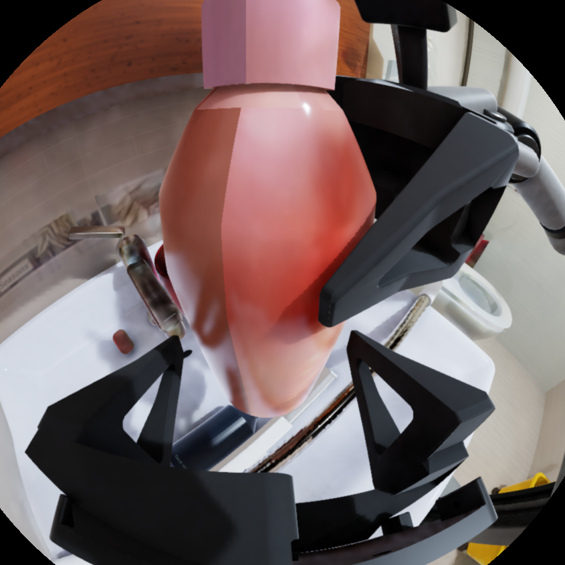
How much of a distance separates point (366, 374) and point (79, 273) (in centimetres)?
34.6

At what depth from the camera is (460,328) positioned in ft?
2.942

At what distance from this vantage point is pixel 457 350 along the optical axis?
10.52 inches

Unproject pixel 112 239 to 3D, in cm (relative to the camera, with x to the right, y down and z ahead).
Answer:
(-22.3, -6.1, 25.4)

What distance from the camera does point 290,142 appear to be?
0.122ft

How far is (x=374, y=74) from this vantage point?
0.232 m

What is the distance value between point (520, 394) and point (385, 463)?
1910mm

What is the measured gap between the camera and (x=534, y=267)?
0.843 metres

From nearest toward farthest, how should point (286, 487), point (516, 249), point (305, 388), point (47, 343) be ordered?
point (286, 487), point (305, 388), point (47, 343), point (516, 249)

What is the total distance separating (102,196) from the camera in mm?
215

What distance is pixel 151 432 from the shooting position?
78mm

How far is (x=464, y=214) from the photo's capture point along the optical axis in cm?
6.6

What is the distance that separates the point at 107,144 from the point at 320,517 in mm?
345

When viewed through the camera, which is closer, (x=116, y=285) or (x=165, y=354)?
(x=165, y=354)

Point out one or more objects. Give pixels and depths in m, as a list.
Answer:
- pole (277, 463): 0.152 m
- brownish metal tap (146, 283): 0.201 m

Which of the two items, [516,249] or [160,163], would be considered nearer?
[160,163]

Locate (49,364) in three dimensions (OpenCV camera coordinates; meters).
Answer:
(-0.347, 0.116, 0.213)

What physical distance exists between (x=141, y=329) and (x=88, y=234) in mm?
155
